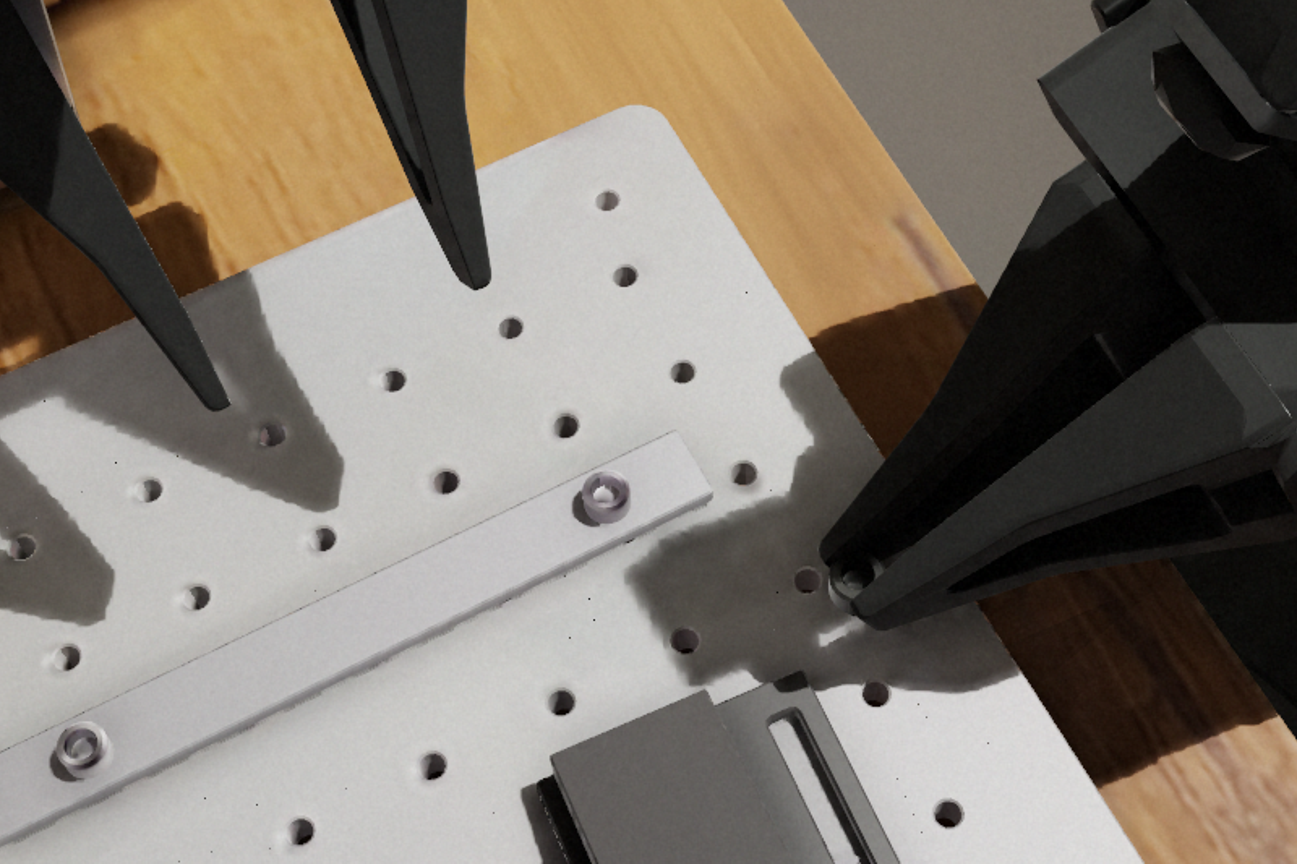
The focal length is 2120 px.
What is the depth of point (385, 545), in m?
0.395
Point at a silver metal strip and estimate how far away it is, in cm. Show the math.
Position in the image: (227, 684)
Opposite edges: (316, 599), (353, 675)
Size in the image = √((353 − 316)² + (675 − 599)²) = 85 px
Physical size ≈ 1.6 cm
Depth = focal length × physical size ÷ size in the image = 2120 × 1.6 ÷ 85 = 39.9 cm
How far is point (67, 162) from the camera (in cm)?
29.9
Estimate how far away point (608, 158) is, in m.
0.437
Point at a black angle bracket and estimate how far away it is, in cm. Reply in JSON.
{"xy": [641, 790], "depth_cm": 35.5}
